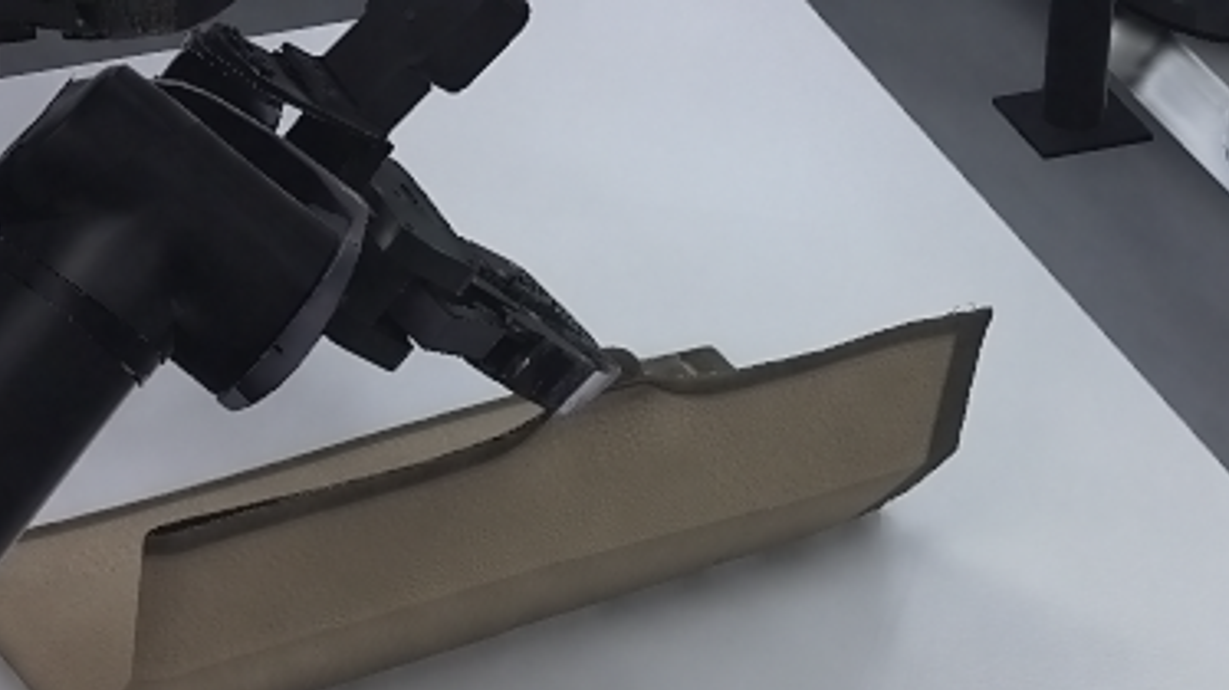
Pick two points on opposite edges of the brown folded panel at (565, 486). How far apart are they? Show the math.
Actual size ≈ 44.0 cm
Edges: (6, 661), (979, 358)
Size in the image = √((979 - 6)² + (661 - 358)²) = 1019 px
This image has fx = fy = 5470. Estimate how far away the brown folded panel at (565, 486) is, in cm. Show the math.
Distance from the camera = focal length · actual size / size in the image = 5470 · 44.0 / 1019 = 236.2 cm
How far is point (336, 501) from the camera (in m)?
2.215
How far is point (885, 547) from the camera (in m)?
2.467
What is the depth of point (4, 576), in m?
2.407
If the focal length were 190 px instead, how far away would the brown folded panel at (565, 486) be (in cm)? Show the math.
Distance from the camera = focal length · actual size / size in the image = 190 · 44.0 / 1019 = 8.2 cm
